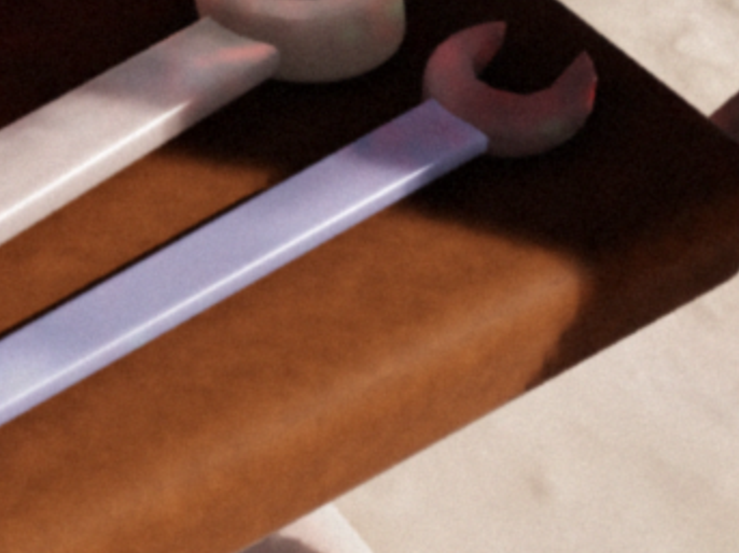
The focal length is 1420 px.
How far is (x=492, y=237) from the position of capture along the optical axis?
0.563 feet

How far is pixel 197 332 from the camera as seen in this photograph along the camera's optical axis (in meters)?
0.159

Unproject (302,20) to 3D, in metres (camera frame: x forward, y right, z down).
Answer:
(0.184, -0.008, -0.032)

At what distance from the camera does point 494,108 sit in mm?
181

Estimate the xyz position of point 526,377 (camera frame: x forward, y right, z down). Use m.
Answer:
(0.175, 0.019, 0.013)

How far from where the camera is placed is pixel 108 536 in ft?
0.471

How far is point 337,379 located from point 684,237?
51 millimetres

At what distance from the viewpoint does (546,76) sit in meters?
0.194

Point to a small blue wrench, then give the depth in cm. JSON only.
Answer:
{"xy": [276, 229], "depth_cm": 16.5}

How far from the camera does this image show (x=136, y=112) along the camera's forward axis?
0.577ft

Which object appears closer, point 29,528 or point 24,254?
point 29,528

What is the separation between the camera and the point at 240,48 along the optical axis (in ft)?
0.609

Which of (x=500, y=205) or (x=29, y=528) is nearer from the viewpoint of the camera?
(x=29, y=528)

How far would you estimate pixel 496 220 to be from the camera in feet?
0.570

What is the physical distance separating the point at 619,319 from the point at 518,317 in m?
0.020

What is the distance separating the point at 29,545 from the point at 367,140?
6.6 centimetres
